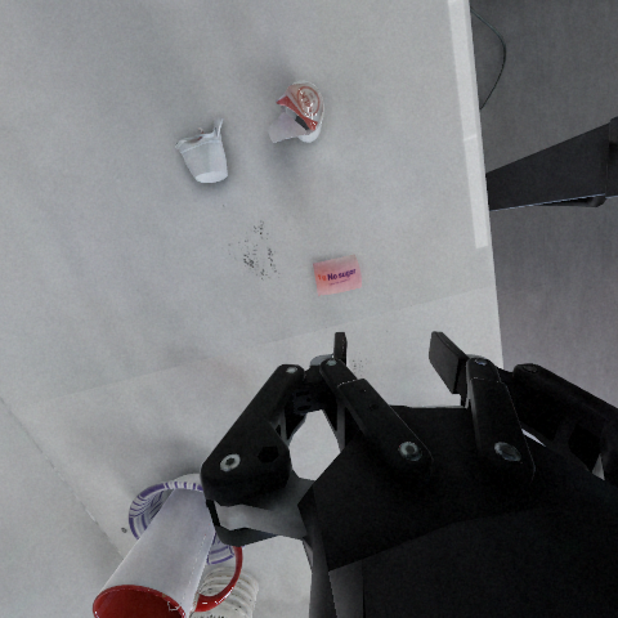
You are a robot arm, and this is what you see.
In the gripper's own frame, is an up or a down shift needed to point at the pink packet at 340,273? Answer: Up.
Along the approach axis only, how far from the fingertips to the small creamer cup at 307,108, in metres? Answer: Roughly 0.073 m.
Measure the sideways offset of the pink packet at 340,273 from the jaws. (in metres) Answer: Left by 0.029 m.
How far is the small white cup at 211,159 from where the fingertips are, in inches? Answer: Roughly 8.1 in.
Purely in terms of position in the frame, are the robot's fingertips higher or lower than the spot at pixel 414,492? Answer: Higher.
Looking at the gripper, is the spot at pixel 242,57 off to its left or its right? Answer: Left.
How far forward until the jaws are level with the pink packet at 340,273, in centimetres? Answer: Roughly 9.8 cm.
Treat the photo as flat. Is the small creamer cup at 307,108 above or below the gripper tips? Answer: Above.
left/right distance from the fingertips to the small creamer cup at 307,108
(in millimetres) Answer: Left by 56 mm.
